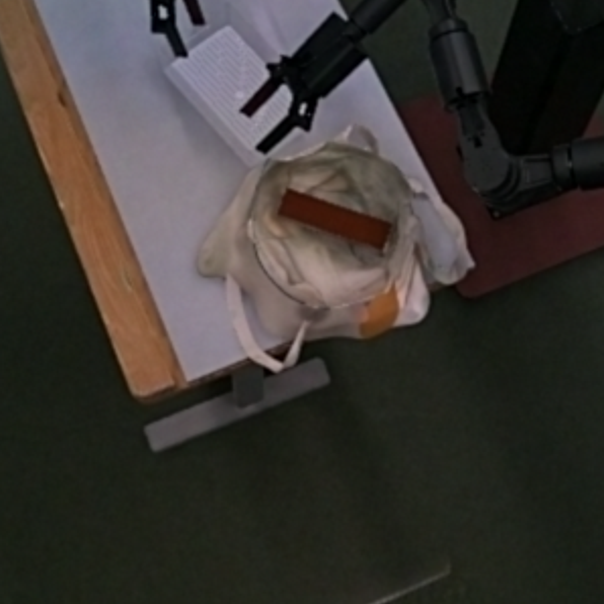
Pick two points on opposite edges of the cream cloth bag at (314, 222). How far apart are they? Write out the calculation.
Physical size ~ 32.2 cm
Endpoints: (276, 158), (380, 334)
Size in pixels = sqrt((380 - 276)**2 + (334 - 158)**2) = 204 px
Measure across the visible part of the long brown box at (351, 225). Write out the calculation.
Physical size ~ 18.3 cm
Endpoints: (281, 202), (390, 239)
Size in pixels = sqrt((390 - 281)**2 + (239 - 202)**2) = 115 px
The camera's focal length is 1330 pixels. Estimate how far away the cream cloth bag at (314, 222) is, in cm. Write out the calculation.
Distance from the camera = focal length * physical size / size in pixels = 1330 * 32.2 / 204 = 209.9 cm
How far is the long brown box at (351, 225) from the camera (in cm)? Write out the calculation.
Distance from the camera = focal length * physical size / size in pixels = 1330 * 18.3 / 115 = 211.6 cm
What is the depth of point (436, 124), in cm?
294.9
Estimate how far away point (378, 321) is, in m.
2.068
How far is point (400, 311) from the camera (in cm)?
208.3
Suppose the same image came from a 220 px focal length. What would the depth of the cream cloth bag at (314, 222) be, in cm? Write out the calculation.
Distance from the camera = focal length * physical size / size in pixels = 220 * 32.2 / 204 = 34.7 cm
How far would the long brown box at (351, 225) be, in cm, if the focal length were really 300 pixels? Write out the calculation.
Distance from the camera = focal length * physical size / size in pixels = 300 * 18.3 / 115 = 47.7 cm
